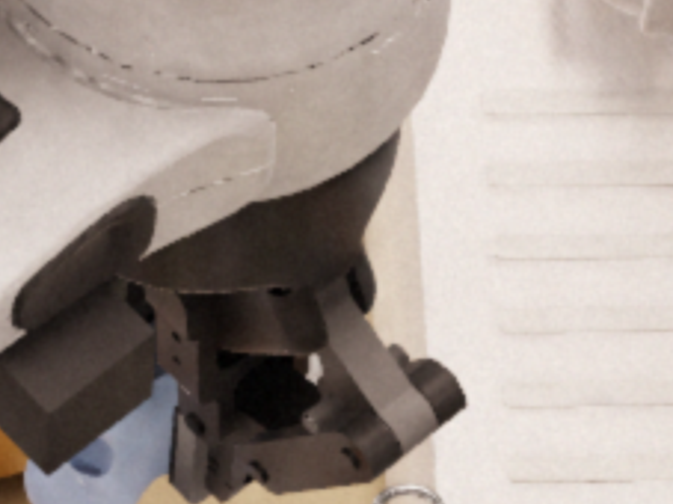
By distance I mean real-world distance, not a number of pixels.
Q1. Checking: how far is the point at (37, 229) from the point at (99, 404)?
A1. 4 centimeters.

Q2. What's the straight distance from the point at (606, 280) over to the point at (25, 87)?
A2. 37 centimeters.

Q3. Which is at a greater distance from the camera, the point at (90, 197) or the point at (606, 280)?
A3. The point at (606, 280).

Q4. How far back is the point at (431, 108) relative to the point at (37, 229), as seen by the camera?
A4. 37 centimeters.

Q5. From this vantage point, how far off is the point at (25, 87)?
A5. 128 centimeters.

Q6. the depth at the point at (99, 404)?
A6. 130 centimeters.

